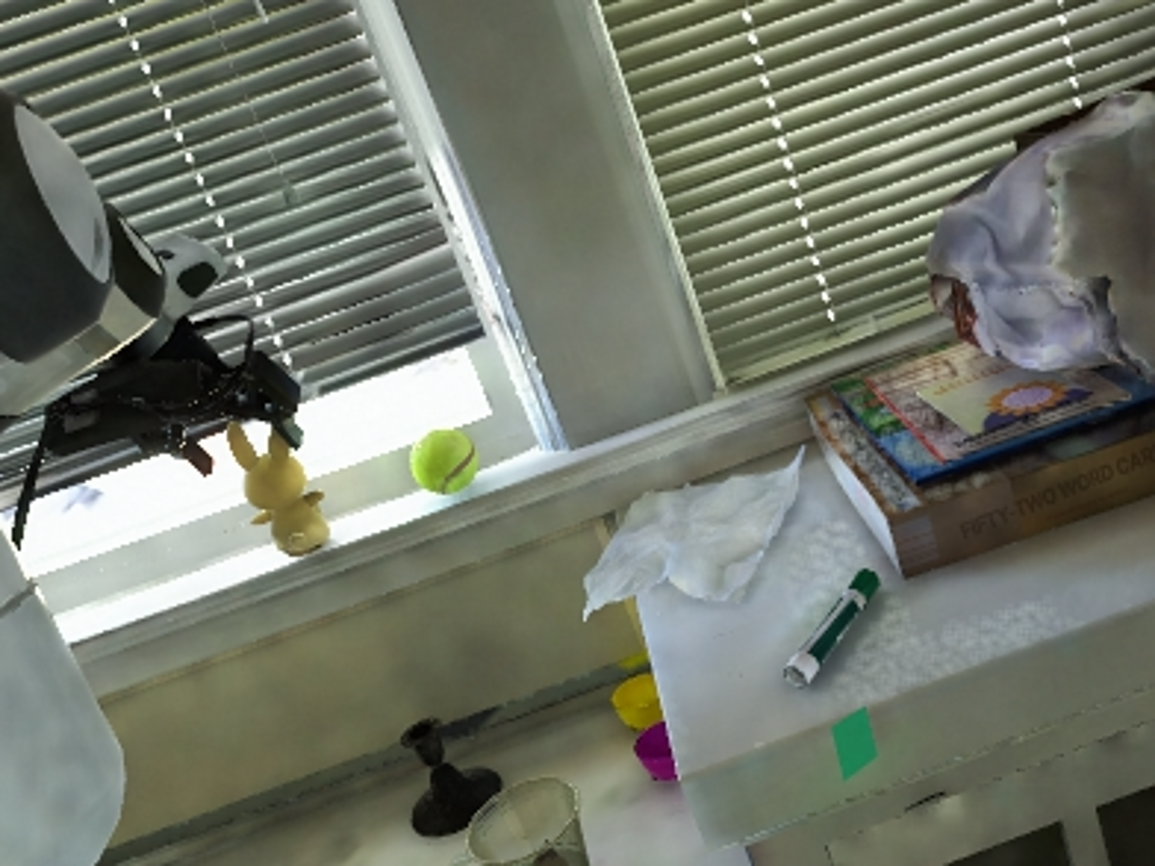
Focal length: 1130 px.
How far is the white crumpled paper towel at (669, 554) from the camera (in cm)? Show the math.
Physical size ≈ 18.5 cm
Edges: (583, 580), (783, 520)
Size in the image = √((783 − 583)² + (580 − 520)²) = 209 px
Distance = focal length × physical size ÷ size in the image = 1130 × 18.5 ÷ 209 = 100.0 cm
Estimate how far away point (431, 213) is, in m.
1.027
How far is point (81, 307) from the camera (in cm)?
41.1
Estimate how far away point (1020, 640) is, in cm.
72.2
